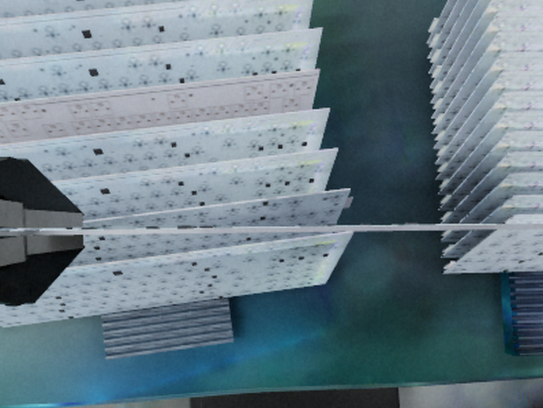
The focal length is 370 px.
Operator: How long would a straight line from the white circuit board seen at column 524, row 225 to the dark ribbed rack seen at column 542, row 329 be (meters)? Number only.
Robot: 0.429
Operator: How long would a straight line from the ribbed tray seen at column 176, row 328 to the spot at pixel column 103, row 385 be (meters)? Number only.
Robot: 0.113
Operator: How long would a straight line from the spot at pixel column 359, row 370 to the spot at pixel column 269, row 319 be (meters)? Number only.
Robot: 0.126
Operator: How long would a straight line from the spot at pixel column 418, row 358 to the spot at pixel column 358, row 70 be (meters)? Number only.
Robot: 0.371
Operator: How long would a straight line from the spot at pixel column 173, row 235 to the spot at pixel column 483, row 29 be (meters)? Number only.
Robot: 0.376
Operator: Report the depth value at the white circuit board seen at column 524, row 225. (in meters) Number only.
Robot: 0.125
